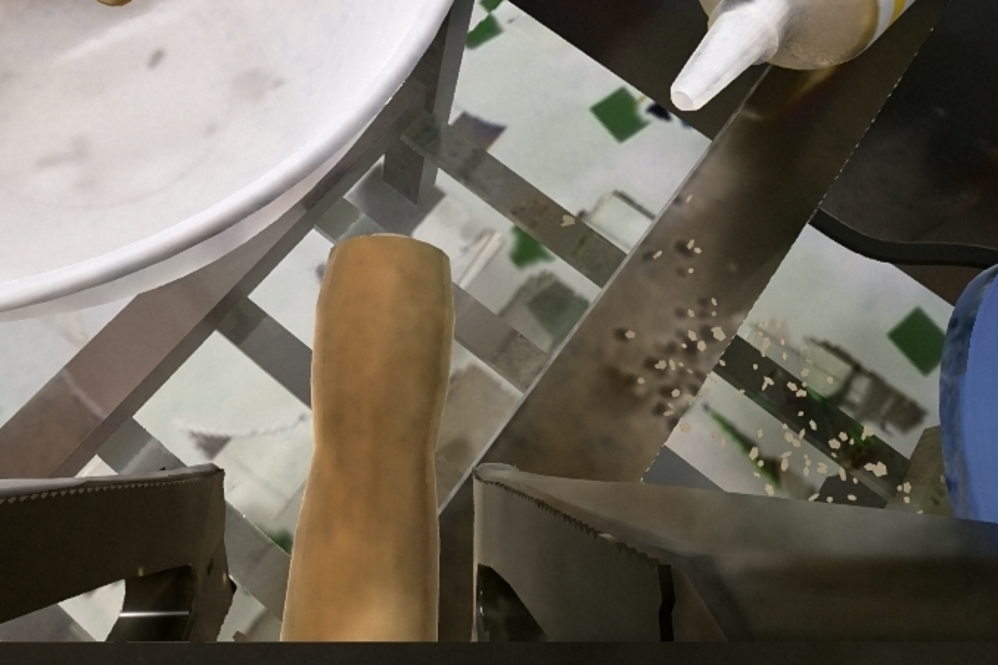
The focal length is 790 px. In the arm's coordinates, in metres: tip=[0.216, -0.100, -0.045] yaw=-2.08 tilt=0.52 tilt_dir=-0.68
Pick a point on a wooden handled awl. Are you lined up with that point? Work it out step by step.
Wooden handled awl: pixel (363, 565)
Spot straight below the gripper: (350, 526)
Offset right in the image ≈ 0.002 m
Offset up in the image ≈ -0.005 m
Image right, in the arm's axes = (cos(yaw), sin(yaw)) = (cos(-2.08), sin(-2.08)) = (-0.487, -0.873)
Image up, in the arm's axes = (-sin(yaw), cos(yaw)) = (0.873, -0.487)
Move = offset right × image right + offset up × image up = 0.002 × (-0.487, -0.873) + (-0.005) × (0.873, -0.487) = (-0.005, 0.001) m
Goal = tip + move = (0.216, -0.100) + (-0.005, 0.001) = (0.211, -0.099) m
Distance to move = √((-0.005)² + 0.001²) = 0.005 m
Lined up (within 0.02 m)? 0.005 < 0.02, so yes
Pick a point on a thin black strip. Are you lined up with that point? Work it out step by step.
Thin black strip: pixel (975, 255)
Spot straight below the gripper: (350, 526)
Offset right in the image ≈ 0.115 m
Offset up in the image ≈ 0.050 m
Image right, in the arm's axes = (cos(yaw), sin(yaw)) = (cos(-2.08), sin(-2.08)) = (-0.487, -0.873)
Image up, in the arm's axes = (-sin(yaw), cos(yaw)) = (0.873, -0.487)
Move = offset right × image right + offset up × image up = 0.115 × (-0.487, -0.873) + 0.050 × (0.873, -0.487) = (-0.012, -0.125) m
Goal = tip + move = (0.216, -0.100) + (-0.012, -0.125) = (0.204, -0.225) m
Distance to move = √((-0.012)² + (-0.125)²) = 0.126 m
Lined up (within 0.02 m)? 0.126 ≥ 0.02, so no
